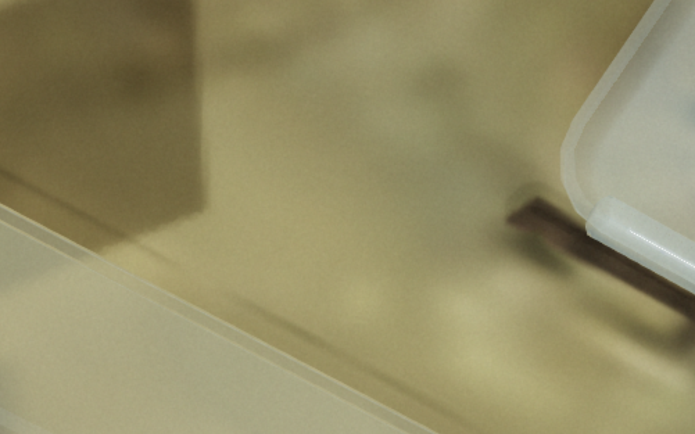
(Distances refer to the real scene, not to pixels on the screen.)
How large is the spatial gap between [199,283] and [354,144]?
0.02 meters

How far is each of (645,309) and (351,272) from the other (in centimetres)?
2.7

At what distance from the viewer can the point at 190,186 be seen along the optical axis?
0.14m

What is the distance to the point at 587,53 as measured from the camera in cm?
13.6

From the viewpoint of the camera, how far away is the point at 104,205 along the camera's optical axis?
0.14 m

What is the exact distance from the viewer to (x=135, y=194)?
138 mm

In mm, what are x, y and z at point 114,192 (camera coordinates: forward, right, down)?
(138, -21, -2)

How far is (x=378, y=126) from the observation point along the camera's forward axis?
13.7 centimetres

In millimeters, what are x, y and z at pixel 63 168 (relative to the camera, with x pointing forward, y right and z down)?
(137, -26, -4)

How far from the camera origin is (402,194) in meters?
0.14

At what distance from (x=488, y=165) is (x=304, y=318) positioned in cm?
2.2

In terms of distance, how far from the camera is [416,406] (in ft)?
0.48

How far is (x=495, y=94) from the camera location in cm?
13.7

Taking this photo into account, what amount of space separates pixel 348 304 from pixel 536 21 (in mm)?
31

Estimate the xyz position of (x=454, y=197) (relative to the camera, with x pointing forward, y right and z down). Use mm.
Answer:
(140, 10, -2)

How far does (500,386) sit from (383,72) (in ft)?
0.11

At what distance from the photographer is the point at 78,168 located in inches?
5.40
